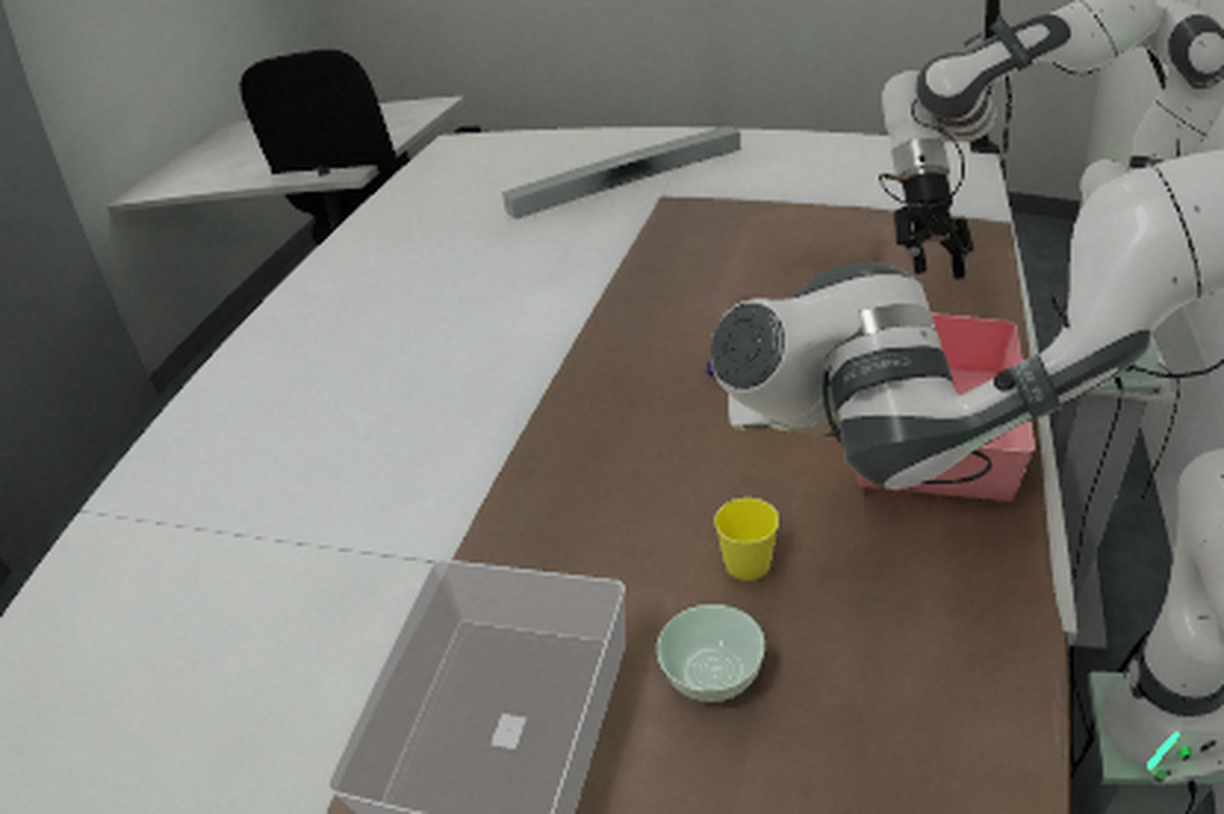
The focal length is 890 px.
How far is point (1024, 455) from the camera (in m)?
1.111
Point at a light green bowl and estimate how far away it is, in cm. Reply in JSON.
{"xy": [697, 668], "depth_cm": 101.5}
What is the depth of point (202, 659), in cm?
106.2
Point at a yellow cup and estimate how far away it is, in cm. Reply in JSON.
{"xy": [747, 561], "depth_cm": 108.0}
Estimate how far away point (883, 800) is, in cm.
88.7
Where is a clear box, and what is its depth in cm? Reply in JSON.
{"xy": [499, 712], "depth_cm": 98.7}
